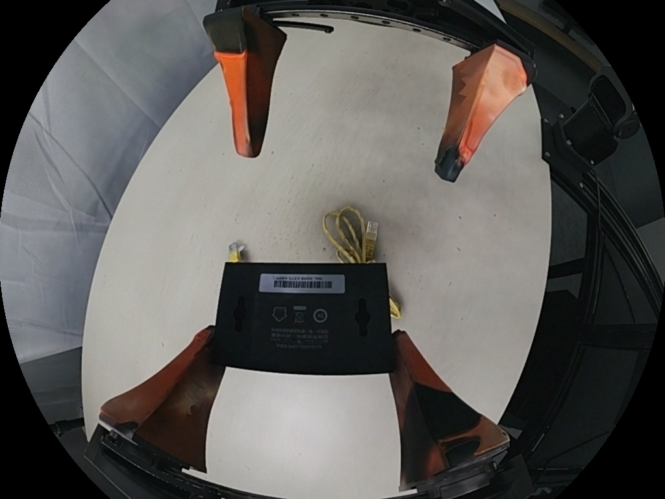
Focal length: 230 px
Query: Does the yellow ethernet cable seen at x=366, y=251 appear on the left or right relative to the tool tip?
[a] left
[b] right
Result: [b]
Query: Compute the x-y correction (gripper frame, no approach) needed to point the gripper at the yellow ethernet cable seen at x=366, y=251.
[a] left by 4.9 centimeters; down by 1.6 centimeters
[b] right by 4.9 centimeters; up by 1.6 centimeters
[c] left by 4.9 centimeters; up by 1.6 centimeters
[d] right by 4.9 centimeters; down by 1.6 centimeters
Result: [d]
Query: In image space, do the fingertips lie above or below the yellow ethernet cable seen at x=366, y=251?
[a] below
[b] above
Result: [a]
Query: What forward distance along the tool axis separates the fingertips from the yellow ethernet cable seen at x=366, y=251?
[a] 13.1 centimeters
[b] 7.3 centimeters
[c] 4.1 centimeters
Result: [a]
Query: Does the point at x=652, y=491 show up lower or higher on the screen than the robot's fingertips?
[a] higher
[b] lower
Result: [b]
